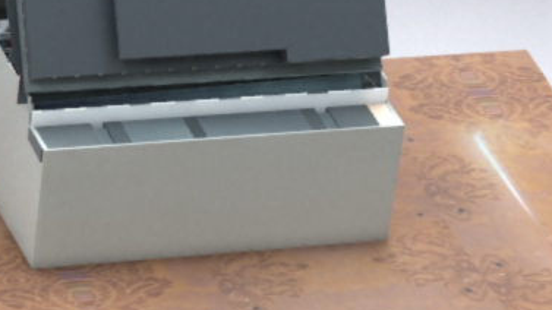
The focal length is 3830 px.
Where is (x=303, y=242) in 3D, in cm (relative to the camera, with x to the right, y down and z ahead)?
(3.3, 10.2, 449.7)

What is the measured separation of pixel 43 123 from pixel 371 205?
41.4 cm

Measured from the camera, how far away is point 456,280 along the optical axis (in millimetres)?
4480

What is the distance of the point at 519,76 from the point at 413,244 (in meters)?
0.465

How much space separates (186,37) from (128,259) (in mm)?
272

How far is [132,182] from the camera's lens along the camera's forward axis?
4.372 metres

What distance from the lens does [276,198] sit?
4.450m

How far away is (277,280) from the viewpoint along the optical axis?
4.434 meters

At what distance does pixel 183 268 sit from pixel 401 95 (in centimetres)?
53.3

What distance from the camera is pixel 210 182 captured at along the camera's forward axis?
4.408 m

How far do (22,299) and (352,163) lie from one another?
1.387 feet

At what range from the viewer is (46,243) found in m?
4.377

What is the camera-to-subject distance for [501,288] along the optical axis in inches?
176.18

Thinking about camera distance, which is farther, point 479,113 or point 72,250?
point 479,113

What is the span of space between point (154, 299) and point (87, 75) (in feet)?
0.874

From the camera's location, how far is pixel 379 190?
4.494 m

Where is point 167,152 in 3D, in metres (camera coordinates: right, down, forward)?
(-0.123, -0.003, 4.367)

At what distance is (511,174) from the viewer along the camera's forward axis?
4707mm

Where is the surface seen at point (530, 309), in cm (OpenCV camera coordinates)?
(29.6, 17.9, 444.4)

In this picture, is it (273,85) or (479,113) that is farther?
(479,113)
